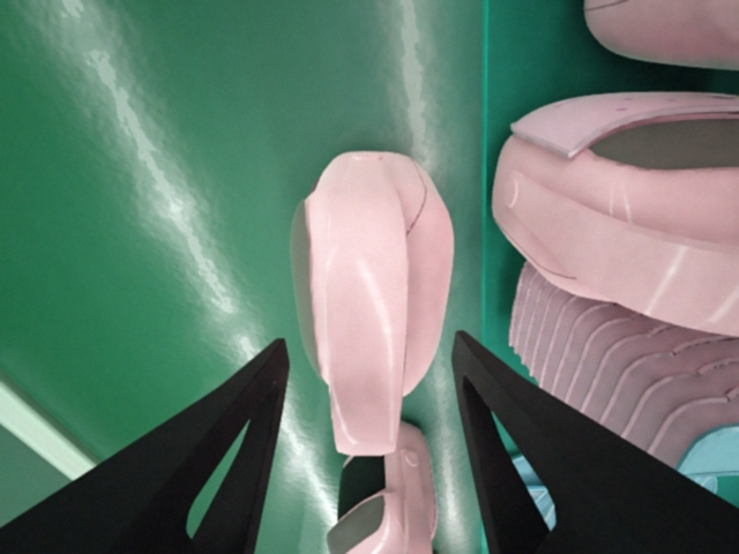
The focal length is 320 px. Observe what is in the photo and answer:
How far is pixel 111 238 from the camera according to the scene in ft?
0.67

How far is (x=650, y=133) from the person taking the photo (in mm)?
99

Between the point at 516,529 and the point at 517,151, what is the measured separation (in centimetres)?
13.8

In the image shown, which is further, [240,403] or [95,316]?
[95,316]

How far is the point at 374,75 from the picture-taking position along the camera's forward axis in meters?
0.16

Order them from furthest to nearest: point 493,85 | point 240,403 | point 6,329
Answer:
point 6,329 > point 493,85 > point 240,403

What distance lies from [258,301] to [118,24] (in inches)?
6.33

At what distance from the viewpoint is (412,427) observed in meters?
0.30

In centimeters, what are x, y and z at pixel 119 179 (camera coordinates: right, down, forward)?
(-14.3, -5.6, 18.5)

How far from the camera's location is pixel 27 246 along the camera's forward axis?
20.6 cm

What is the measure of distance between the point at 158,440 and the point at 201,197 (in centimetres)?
16.2

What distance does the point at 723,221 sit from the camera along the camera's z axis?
9.4 centimetres

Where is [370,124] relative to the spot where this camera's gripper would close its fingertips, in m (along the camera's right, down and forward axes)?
(0.000, -0.106, 0.055)

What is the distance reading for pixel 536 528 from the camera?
0.08 m

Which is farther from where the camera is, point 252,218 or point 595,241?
point 252,218

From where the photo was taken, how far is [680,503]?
4.4cm

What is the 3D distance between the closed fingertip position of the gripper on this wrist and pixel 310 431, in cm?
23.9

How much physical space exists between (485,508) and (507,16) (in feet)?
0.62

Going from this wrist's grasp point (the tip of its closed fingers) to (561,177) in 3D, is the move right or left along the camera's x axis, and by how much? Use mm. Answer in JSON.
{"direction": "right", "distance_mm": 67}

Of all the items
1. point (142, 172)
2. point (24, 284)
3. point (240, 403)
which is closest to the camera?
point (240, 403)

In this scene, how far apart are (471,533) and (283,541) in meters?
0.26

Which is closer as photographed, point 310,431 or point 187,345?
point 187,345

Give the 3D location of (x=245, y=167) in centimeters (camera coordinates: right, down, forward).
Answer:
(-7.0, -6.1, 18.2)

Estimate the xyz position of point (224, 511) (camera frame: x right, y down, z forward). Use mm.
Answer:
(-38, 62, 86)

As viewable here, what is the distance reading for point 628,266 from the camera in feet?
0.28

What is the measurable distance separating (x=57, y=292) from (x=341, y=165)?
0.23 metres

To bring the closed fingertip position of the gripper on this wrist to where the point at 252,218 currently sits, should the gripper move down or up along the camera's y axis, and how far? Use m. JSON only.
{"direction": "up", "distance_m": 0.061}
